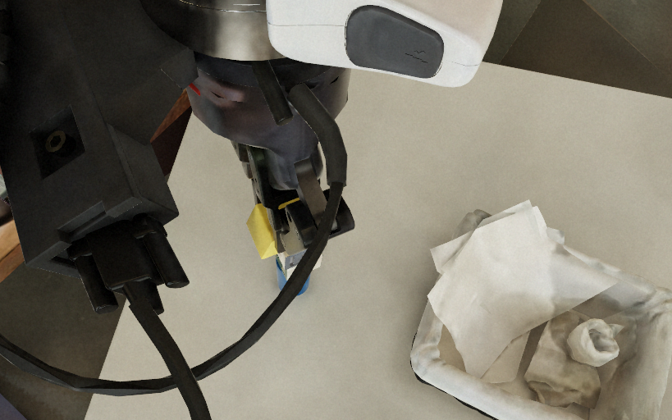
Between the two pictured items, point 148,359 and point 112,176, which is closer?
point 112,176

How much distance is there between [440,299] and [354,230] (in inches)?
5.78

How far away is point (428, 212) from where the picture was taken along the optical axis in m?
0.520

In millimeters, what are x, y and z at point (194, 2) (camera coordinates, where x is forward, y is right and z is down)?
(156, -42, -62)

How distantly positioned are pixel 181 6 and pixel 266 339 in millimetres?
340

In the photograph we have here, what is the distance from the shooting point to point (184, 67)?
0.578ft

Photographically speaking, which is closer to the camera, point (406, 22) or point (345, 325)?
point (406, 22)

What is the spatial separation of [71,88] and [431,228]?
400mm

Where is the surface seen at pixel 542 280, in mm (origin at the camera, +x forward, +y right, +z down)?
(419, 172, 59)

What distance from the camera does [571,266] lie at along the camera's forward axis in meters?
0.411

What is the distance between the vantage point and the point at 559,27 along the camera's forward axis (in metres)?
0.792

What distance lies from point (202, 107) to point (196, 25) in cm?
5.6

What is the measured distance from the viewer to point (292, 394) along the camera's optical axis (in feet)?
1.414

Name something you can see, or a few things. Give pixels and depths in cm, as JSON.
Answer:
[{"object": "beige crumpled paper", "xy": [555, 398], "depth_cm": 41.6}, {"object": "folded white napkin", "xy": [502, 300], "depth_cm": 42.9}]

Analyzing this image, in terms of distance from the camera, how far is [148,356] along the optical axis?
0.435 metres

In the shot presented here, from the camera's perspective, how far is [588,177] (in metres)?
0.557

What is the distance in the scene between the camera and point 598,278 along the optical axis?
0.410 m

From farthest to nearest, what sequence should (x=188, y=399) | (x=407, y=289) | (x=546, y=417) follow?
(x=407, y=289) → (x=546, y=417) → (x=188, y=399)
